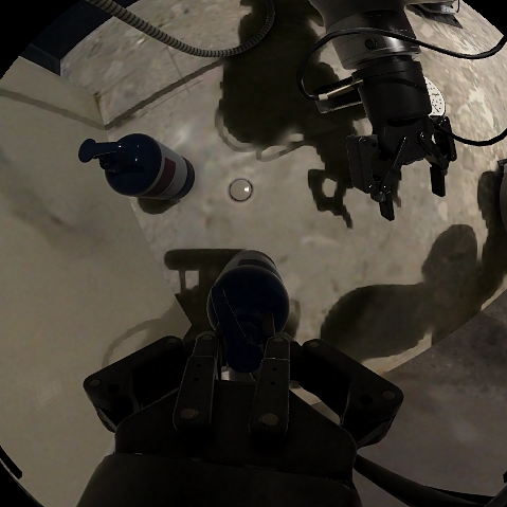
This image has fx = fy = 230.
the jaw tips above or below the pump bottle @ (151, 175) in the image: below
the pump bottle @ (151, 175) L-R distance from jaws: 10.2 centimeters left
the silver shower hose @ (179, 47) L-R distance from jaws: 10.3 centimeters left
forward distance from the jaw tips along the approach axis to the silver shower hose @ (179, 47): 10.3 centimeters
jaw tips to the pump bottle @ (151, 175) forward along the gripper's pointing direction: 6.8 centimeters
